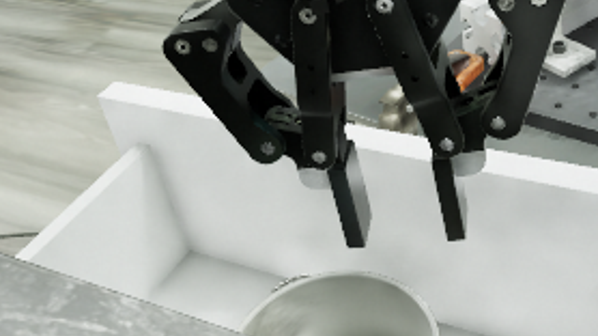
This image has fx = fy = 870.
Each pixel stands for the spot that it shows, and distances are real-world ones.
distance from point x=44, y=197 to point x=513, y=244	64 inches
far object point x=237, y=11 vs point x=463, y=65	point x=463, y=65
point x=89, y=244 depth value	23 inches
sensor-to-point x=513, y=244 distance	19 inches
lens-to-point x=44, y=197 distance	78 inches
